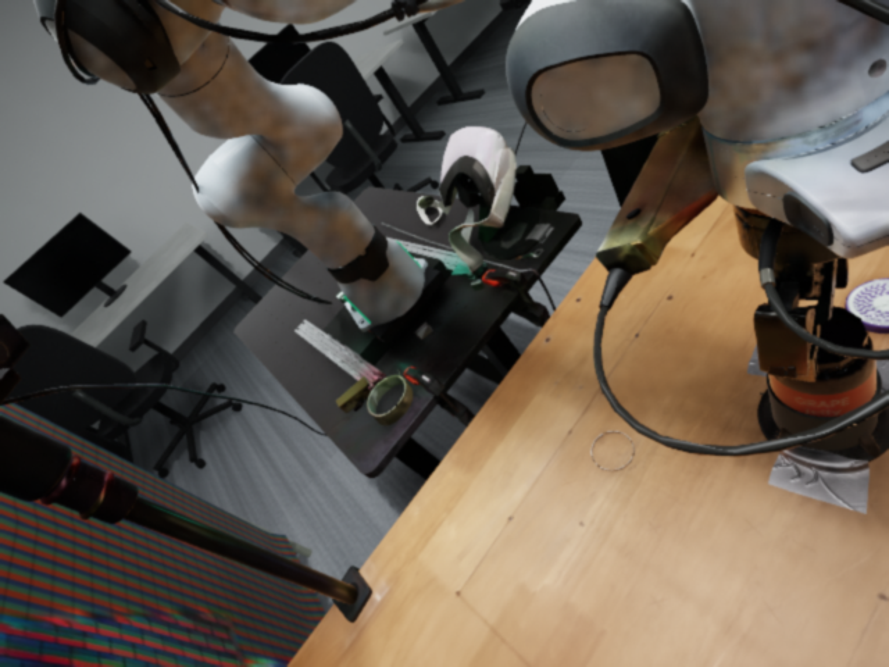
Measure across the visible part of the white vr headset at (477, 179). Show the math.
Real size ~ 24.3 cm
Edges: (467, 265), (484, 128)
Size in the image = sqrt((484 - 467)**2 + (265 - 128)**2) = 138 px
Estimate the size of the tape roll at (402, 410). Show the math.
Real size ~ 7.9 cm
Edges: (373, 416), (406, 383)
Size in the image = sqrt((406 - 373)**2 + (416 - 383)**2) = 47 px
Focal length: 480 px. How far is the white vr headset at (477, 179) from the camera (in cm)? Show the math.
Distance from the camera = focal length * real size / size in the image = 480 * 24.3 / 138 = 84.5 cm
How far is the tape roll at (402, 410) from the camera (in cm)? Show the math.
Distance from the camera = focal length * real size / size in the image = 480 * 7.9 / 47 = 80.7 cm
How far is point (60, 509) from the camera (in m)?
0.978
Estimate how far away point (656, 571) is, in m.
0.455
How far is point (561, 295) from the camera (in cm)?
199.6
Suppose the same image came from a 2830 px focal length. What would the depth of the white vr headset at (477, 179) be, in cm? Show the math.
Distance from the camera = focal length * real size / size in the image = 2830 * 24.3 / 138 = 498.3 cm
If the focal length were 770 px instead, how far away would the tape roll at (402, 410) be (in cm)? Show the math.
Distance from the camera = focal length * real size / size in the image = 770 * 7.9 / 47 = 129.4 cm
